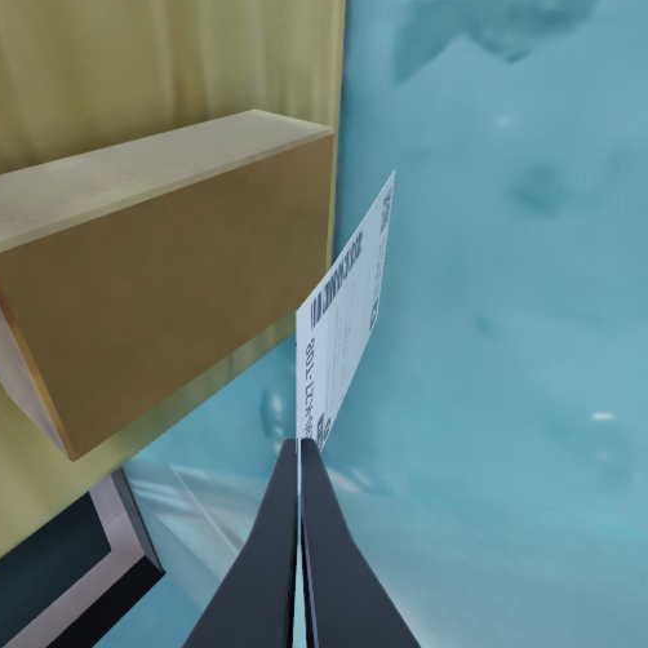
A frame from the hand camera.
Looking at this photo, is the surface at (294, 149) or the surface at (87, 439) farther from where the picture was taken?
Farther: the surface at (294, 149)
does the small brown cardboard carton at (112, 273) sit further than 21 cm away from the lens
No
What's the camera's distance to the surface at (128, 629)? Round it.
The surface at (128, 629) sits about 150 cm away.
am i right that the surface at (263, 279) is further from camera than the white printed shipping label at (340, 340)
Yes
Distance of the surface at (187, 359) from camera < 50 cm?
Yes
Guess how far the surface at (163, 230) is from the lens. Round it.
Roughly 15 cm.
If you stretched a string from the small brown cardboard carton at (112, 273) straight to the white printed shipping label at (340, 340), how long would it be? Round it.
approx 8 cm
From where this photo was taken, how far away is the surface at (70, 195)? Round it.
About 13 cm from the camera.
